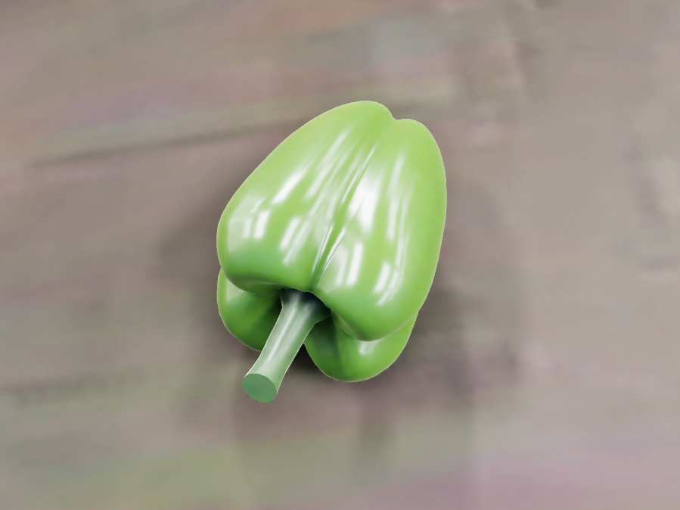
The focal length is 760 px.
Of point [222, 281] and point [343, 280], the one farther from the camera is point [222, 281].
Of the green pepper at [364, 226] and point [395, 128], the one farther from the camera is point [395, 128].
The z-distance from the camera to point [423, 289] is 14.0cm.
